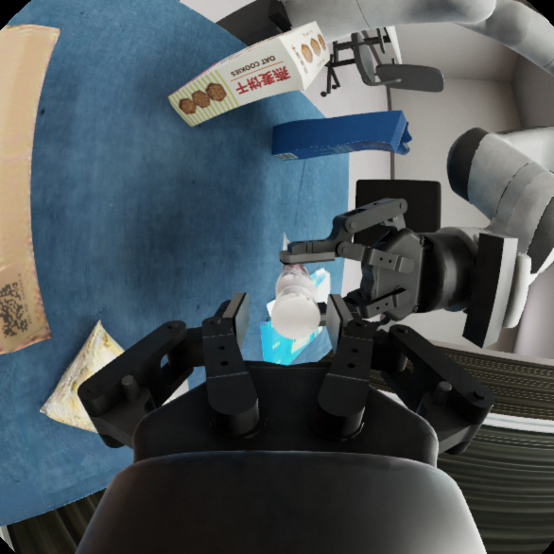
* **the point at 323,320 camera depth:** 196mm
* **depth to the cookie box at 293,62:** 154mm
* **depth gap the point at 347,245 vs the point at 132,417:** 120mm
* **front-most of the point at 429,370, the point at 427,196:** the point at 429,370
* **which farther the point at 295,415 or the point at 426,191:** the point at 426,191
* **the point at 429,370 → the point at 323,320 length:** 121mm
